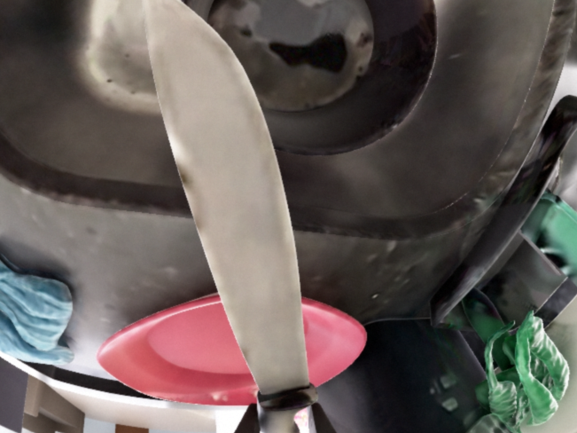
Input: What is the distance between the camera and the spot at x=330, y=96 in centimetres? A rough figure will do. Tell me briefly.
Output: The spot at x=330, y=96 is at a depth of 21 cm.
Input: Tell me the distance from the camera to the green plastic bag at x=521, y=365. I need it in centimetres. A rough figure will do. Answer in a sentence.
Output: The depth of the green plastic bag at x=521, y=365 is 11 cm.
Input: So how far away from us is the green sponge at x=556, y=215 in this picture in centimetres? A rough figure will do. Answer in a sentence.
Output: From where the picture was taken, the green sponge at x=556, y=215 is about 8 cm away.
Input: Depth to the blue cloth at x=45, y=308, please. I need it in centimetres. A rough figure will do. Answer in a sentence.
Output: The camera's distance to the blue cloth at x=45, y=308 comes out to 10 cm.
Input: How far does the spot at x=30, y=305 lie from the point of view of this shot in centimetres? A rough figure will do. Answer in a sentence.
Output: The range from the camera to the spot at x=30, y=305 is 9 cm.
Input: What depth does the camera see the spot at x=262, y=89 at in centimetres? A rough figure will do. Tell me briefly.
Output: The depth of the spot at x=262, y=89 is 19 cm.
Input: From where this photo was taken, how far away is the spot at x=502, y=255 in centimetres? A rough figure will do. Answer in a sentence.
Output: Looking through the camera, the spot at x=502, y=255 is about 18 cm away.
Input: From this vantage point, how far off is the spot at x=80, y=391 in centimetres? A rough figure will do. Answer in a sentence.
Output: Looking through the camera, the spot at x=80, y=391 is about 18 cm away.
